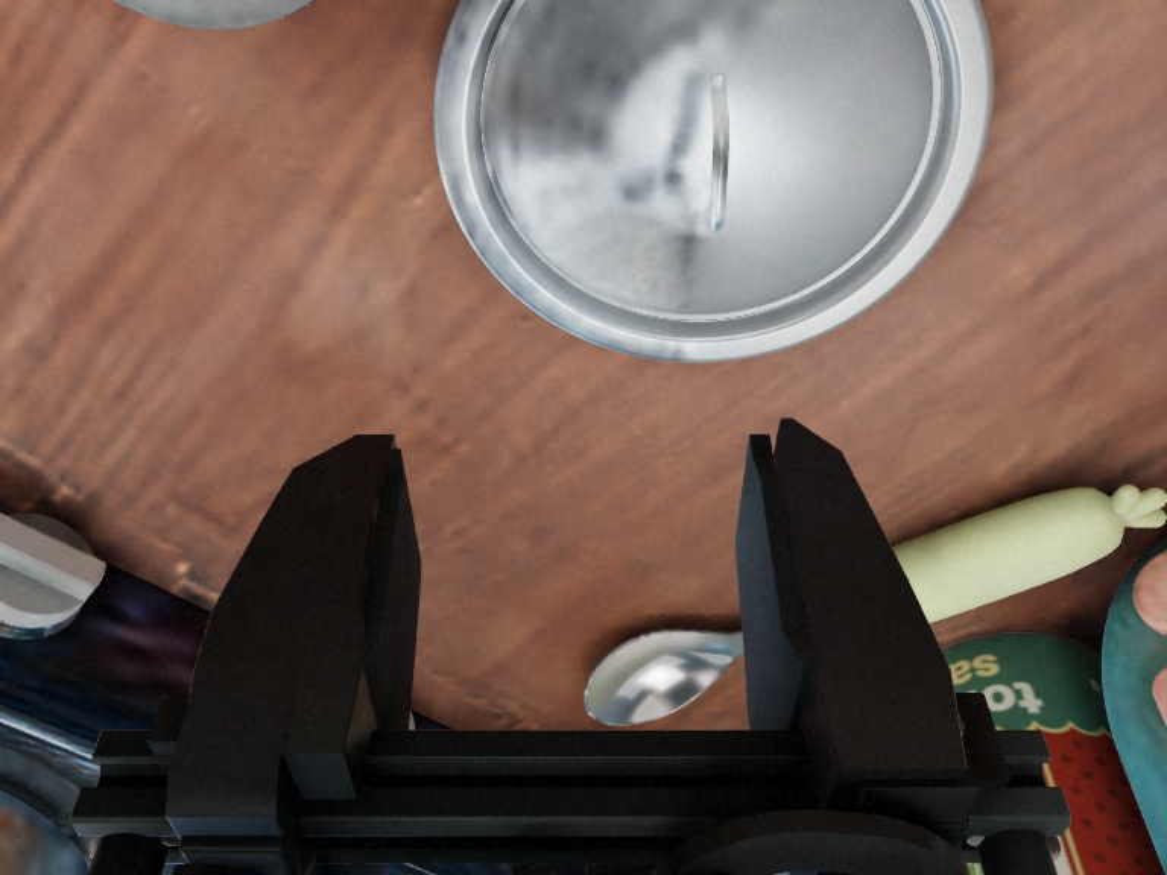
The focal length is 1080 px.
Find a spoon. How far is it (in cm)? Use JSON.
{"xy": [994, 565], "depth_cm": 24.4}
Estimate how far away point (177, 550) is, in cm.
27.4
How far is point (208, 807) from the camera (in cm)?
10.0
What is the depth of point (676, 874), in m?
0.098
